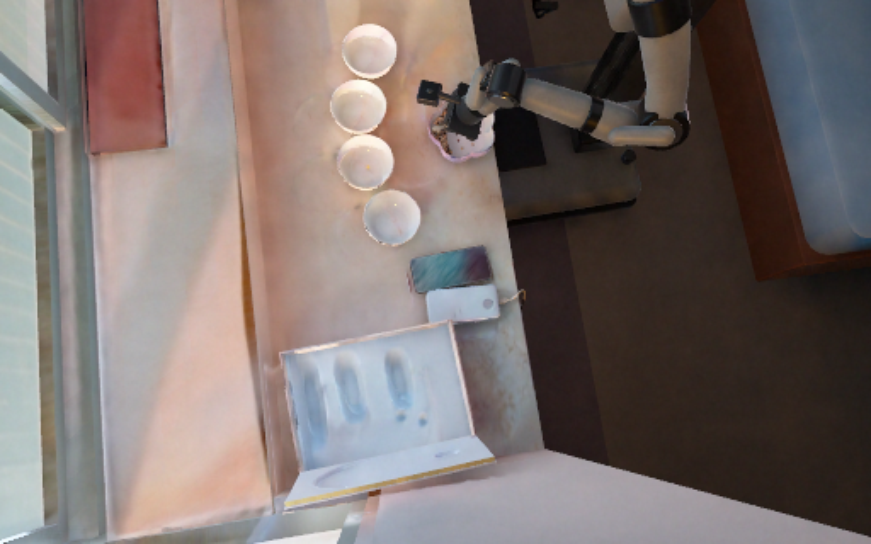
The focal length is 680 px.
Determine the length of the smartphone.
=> 0.17 m
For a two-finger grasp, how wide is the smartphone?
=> 0.08 m
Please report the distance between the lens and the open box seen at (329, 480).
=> 1.13 m
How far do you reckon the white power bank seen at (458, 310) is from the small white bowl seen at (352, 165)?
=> 0.39 m
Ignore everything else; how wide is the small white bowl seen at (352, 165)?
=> 0.12 m
